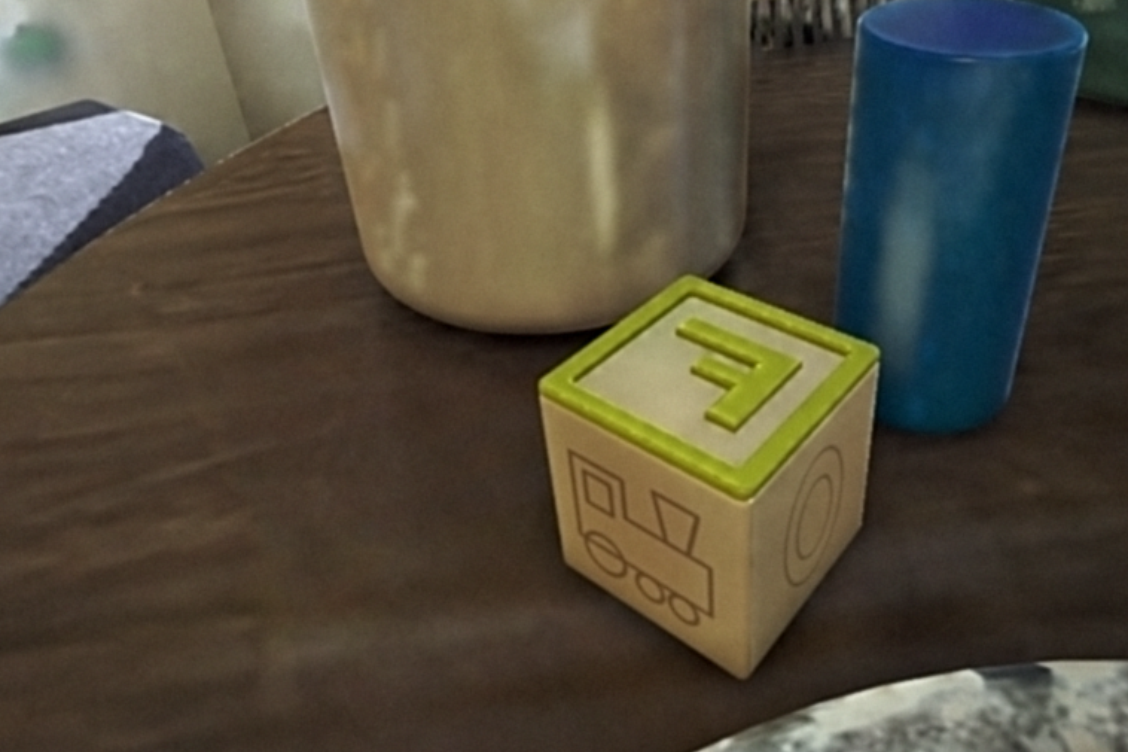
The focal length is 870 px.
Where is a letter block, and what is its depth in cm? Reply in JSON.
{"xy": [765, 434], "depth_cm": 9.2}
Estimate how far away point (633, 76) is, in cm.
13.2
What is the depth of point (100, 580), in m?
0.115
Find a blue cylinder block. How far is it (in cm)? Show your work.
Pixel: (971, 250)
Endpoints: (843, 191), (1044, 231)
Apparent size = √((1044 − 843)² + (231 − 191)²) = 205 px
Real size ≈ 2.8 cm
Distance from the camera = focal length × real size / apparent size = 870 × 2.8 / 205 = 11.9 cm
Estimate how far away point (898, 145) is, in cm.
11.3
